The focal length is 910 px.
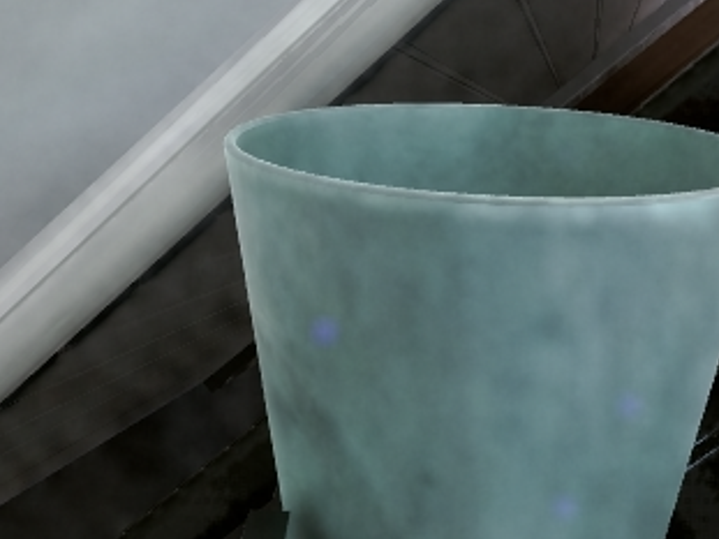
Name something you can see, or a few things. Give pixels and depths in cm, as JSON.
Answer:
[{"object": "light teal cup", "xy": [445, 373], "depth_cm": 12.1}]

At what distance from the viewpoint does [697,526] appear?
0.240 metres

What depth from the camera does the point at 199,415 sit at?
1.031 m

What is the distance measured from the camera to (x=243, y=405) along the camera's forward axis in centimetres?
112.5

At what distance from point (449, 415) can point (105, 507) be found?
748mm

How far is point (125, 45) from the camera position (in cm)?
17.0

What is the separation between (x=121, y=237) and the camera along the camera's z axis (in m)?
0.240

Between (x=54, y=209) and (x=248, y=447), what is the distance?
85 mm

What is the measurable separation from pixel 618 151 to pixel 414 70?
0.185m

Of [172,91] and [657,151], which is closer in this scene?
[657,151]

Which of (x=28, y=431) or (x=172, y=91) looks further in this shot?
(x=28, y=431)

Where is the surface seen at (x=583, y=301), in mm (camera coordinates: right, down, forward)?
(29, 4, 116)

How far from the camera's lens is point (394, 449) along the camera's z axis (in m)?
0.130

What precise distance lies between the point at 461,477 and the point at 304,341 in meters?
0.030

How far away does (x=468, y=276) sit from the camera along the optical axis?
0.376 feet

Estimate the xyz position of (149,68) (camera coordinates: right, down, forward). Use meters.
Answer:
(-0.043, -0.041, 0.186)

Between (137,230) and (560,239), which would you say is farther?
(137,230)

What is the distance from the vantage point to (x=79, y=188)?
0.221 m
